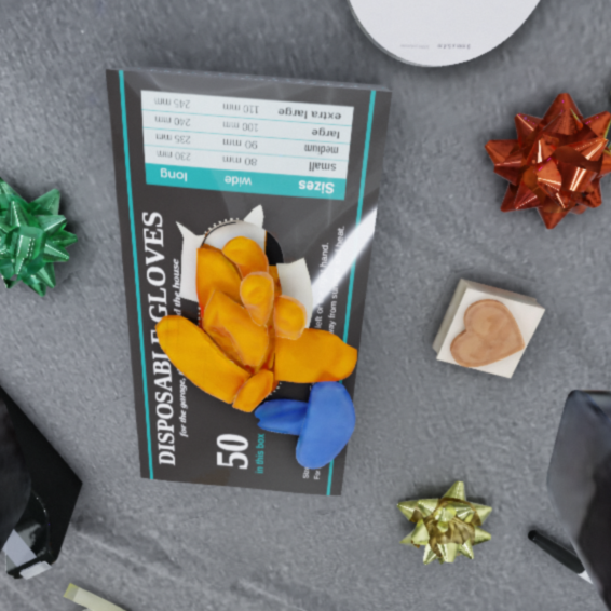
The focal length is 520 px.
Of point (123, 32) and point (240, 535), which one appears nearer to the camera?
point (123, 32)

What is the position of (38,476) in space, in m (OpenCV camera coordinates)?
(-0.191, 0.123, 0.368)

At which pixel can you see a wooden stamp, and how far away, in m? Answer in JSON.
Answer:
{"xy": [484, 340], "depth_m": 0.320}

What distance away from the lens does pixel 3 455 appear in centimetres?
7.8

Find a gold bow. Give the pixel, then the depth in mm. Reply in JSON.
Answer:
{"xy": [445, 540], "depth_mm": 390}

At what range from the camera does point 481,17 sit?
253 millimetres

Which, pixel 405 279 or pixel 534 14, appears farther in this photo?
pixel 405 279

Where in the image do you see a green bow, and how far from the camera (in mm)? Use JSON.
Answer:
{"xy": [17, 250], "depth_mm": 307}

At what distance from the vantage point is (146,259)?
272 mm

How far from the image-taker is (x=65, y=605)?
1.545ft

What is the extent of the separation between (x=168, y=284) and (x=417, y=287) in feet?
0.508

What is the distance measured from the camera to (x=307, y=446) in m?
0.302

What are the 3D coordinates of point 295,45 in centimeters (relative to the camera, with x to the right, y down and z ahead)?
(-0.6, -13.9, 28.2)

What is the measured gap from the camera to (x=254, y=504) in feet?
1.351

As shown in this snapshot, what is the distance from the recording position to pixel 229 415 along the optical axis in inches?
12.05

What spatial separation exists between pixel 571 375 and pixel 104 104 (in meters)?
0.342

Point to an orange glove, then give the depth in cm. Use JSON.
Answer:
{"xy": [272, 330], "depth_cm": 27.2}

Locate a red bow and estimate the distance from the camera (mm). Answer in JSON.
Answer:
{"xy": [535, 170], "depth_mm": 273}

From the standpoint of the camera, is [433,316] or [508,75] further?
[433,316]

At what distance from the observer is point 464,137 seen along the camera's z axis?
0.973ft

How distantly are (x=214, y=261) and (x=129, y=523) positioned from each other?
0.283 metres

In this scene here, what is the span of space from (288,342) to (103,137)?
16.3 cm
